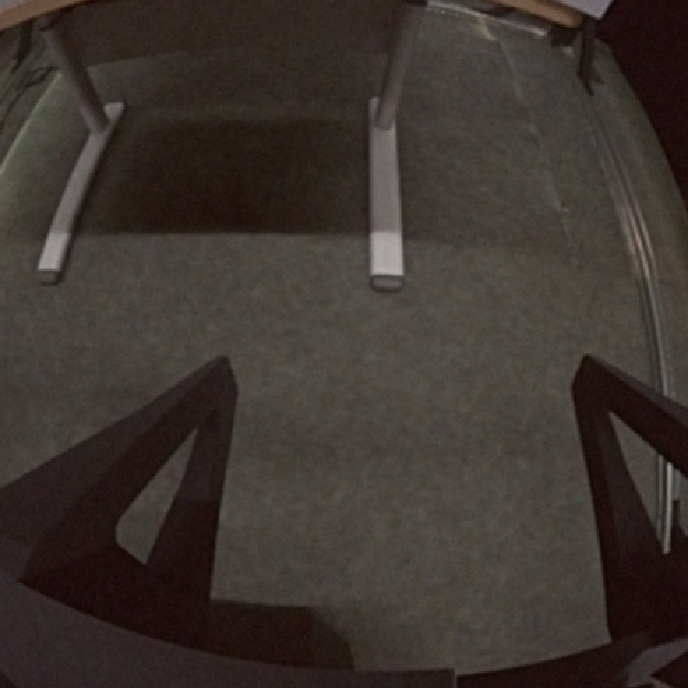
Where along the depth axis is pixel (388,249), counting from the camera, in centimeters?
69.9 cm
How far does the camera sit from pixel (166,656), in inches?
1.1 in
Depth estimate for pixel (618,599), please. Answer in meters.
0.067 m
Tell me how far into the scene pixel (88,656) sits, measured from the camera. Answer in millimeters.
27 mm
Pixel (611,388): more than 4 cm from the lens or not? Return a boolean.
true
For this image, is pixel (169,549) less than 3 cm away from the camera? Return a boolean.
false
